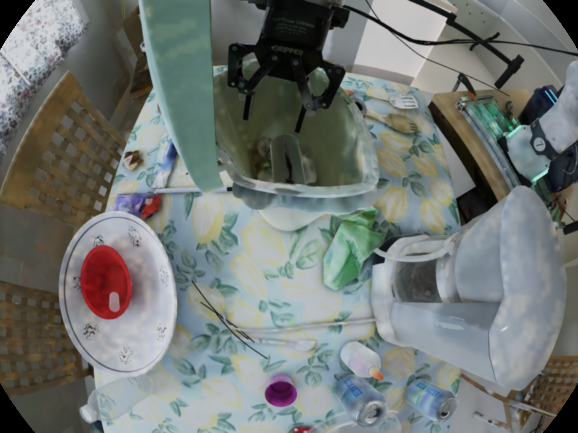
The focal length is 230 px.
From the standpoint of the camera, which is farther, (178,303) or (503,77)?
(503,77)

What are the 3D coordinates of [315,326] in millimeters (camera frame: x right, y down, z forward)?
(49, 205, 392)

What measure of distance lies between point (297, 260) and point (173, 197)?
0.981ft

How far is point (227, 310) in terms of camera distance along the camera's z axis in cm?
39.7

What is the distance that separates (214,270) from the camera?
0.42 metres

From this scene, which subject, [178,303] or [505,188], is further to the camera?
[505,188]

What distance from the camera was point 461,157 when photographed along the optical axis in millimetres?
555

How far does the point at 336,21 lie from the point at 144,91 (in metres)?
1.27

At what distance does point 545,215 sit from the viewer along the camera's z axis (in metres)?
0.15

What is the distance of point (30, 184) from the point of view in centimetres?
32.6

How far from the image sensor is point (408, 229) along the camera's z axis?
18.31 inches

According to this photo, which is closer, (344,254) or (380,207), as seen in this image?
(344,254)

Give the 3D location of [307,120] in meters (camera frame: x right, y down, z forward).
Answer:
(0.035, -0.182, 0.412)

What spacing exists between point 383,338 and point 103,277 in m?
0.61

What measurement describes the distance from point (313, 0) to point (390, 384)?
0.63 meters

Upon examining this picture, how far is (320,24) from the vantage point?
0.589 feet

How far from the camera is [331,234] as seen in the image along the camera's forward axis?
1.486 feet
